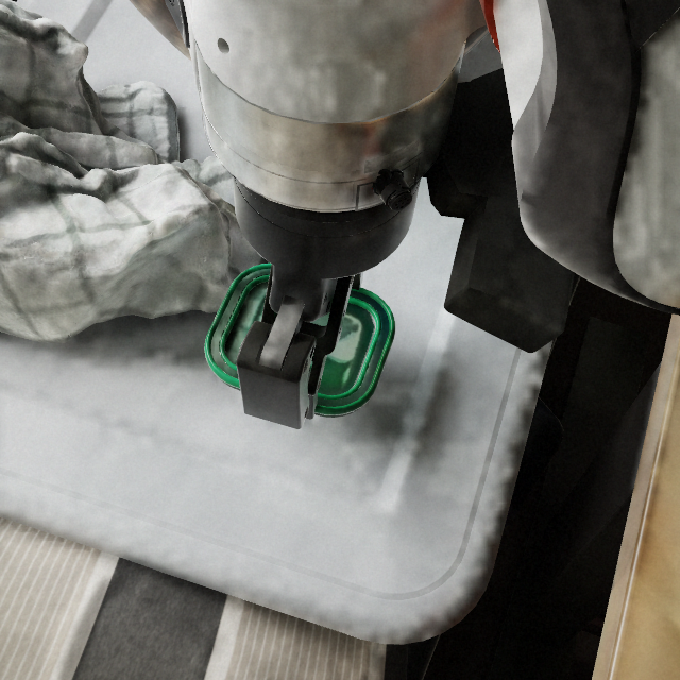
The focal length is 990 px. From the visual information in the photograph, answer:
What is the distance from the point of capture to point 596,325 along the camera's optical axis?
1151 millimetres

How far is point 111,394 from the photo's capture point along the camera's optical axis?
54.0cm

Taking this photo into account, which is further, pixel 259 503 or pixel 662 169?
pixel 259 503

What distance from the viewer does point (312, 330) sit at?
436mm

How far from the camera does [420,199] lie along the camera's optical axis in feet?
2.002

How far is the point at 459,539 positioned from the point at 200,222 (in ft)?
0.694

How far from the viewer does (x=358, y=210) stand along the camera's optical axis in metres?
0.345

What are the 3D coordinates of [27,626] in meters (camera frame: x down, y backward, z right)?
(0.136, -0.469, -0.148)

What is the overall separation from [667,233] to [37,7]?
577mm

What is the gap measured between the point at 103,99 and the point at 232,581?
328mm

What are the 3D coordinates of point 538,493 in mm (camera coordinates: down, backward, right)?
(164, -1057, 212)

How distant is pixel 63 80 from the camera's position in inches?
21.99

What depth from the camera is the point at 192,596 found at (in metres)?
0.497

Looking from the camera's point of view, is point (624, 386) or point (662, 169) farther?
point (624, 386)

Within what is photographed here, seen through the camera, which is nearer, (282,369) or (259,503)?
(282,369)

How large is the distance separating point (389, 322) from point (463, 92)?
17.3cm

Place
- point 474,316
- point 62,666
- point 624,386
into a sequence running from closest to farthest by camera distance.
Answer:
point 474,316 → point 62,666 → point 624,386

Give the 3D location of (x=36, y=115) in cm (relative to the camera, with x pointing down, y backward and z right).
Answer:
(-12.6, -55.4, -17.0)

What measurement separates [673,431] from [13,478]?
324 mm

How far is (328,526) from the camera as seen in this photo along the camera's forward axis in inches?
19.42

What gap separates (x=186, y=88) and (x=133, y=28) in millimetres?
64

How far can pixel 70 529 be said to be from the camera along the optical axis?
500 millimetres

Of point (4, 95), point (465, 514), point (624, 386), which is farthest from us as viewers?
point (624, 386)
